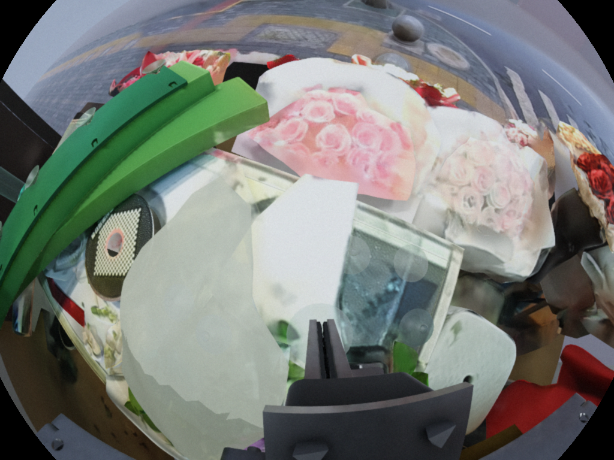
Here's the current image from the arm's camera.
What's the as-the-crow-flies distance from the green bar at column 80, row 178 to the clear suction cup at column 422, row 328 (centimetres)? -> Looks like 45.4 cm.
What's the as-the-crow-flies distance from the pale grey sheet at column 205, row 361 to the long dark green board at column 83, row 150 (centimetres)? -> Looks like 31.0 cm.
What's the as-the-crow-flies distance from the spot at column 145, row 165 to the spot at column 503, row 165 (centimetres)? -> Looks like 66.1 cm.
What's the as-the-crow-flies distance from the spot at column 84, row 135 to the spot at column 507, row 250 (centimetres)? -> Looks like 78.4 cm.
